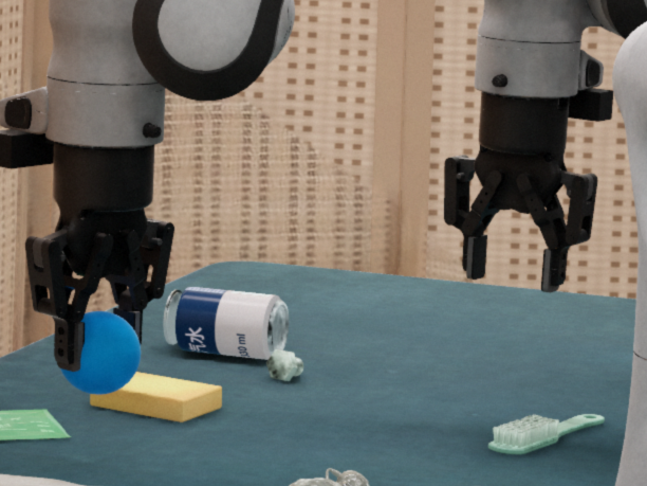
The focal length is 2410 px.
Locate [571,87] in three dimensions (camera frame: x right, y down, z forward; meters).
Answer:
(0.209, -0.131, 2.031)

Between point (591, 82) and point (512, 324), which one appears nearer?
point (591, 82)

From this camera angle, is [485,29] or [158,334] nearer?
[485,29]

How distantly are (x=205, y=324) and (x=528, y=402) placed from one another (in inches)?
13.10

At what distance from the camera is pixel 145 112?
176.0 centimetres

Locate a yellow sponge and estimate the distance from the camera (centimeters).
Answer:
[177, 405], 209.5 centimeters

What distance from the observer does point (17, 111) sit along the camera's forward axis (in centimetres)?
180.4

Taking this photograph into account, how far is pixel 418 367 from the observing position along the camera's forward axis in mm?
2348

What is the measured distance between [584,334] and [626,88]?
0.80 m

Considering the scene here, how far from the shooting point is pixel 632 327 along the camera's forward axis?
2581 mm

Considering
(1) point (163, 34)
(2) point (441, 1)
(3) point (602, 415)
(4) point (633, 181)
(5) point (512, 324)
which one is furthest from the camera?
(2) point (441, 1)

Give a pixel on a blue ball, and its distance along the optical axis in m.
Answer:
(100, 352), 1.793 m

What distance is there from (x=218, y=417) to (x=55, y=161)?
414 millimetres

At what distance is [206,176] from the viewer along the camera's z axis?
295.1cm

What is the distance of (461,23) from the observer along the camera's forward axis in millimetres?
2894

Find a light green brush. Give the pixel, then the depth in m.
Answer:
(534, 427), 2.053 m

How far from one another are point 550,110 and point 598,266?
946mm

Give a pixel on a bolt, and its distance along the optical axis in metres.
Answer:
(281,369), 2.263 metres

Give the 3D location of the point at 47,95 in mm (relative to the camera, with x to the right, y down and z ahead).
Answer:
(-203, -108, 1771)

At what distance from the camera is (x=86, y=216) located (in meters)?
1.78

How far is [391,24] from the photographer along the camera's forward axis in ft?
9.48
